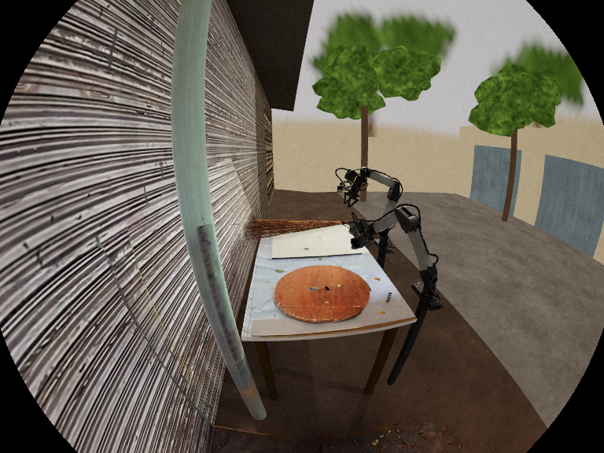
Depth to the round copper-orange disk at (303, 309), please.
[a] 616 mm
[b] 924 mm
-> b
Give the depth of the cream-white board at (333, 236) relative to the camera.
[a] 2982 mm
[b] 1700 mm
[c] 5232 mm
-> b
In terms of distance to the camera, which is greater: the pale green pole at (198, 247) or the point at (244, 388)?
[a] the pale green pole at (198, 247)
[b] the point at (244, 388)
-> b
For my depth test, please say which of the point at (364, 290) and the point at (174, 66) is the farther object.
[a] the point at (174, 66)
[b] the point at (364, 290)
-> b
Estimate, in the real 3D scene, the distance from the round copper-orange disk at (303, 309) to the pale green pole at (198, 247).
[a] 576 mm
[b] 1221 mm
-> a
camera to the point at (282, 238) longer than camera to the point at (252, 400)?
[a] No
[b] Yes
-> b
